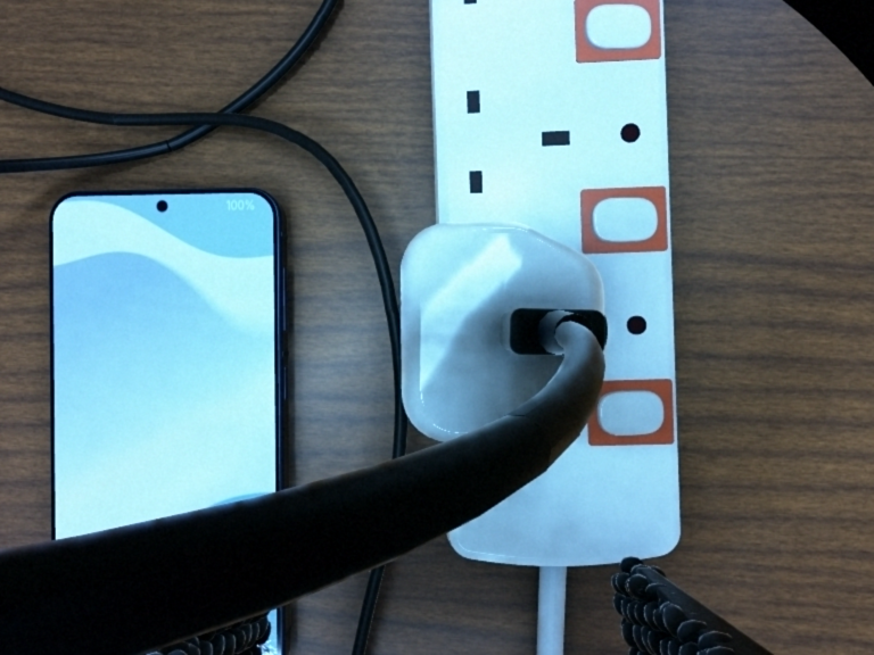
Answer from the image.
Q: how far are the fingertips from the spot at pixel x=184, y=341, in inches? 4.5
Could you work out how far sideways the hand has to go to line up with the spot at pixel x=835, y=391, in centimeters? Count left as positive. -12.6
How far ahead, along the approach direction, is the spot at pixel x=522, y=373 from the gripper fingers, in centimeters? 2.6
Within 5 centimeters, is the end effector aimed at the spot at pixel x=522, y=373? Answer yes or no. Yes.
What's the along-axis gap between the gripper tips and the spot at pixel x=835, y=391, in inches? 3.0
